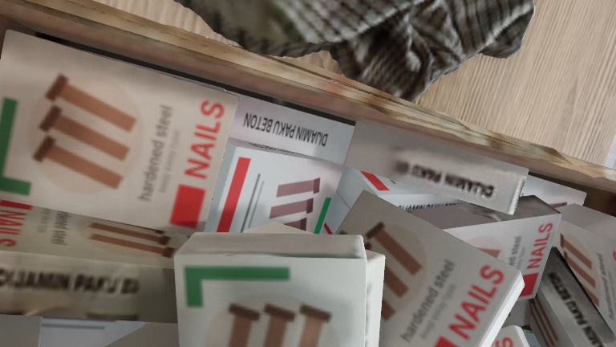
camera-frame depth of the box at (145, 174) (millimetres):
194
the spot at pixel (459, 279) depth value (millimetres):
208
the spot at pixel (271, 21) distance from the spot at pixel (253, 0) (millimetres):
18
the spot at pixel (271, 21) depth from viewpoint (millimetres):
304
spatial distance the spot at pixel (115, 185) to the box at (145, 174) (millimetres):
13
